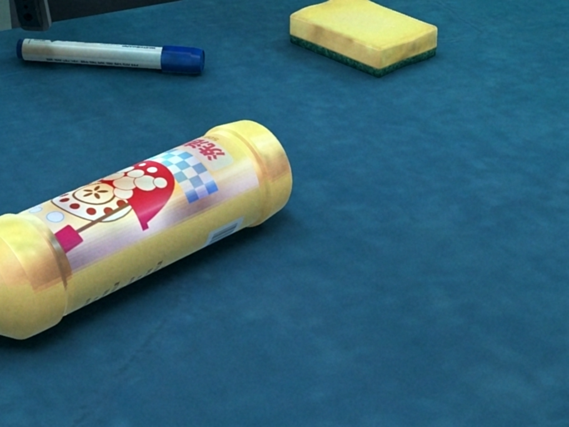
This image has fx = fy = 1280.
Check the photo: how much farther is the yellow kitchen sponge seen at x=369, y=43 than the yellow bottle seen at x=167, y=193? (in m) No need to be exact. 0.26 m
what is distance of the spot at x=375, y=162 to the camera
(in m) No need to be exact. 0.82 m
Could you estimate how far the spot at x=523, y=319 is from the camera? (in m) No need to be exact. 0.67 m
